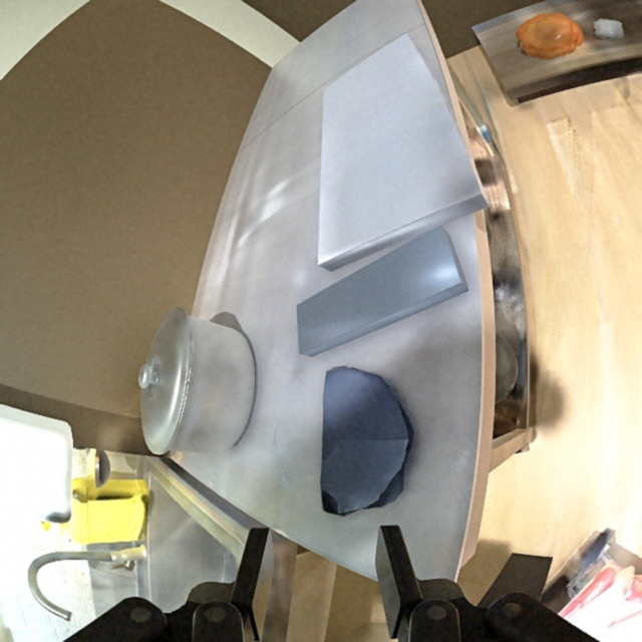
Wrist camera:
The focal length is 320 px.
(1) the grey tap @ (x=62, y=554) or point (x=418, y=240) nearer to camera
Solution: Point (x=418, y=240)
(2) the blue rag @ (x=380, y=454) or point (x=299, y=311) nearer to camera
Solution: The blue rag @ (x=380, y=454)
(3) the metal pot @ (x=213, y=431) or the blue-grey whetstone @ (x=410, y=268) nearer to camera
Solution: The blue-grey whetstone
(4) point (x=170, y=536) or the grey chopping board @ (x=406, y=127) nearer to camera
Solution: The grey chopping board @ (x=406, y=127)
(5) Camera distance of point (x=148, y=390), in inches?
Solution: About 13.6 inches
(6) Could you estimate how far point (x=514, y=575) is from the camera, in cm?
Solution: About 51.5 centimeters
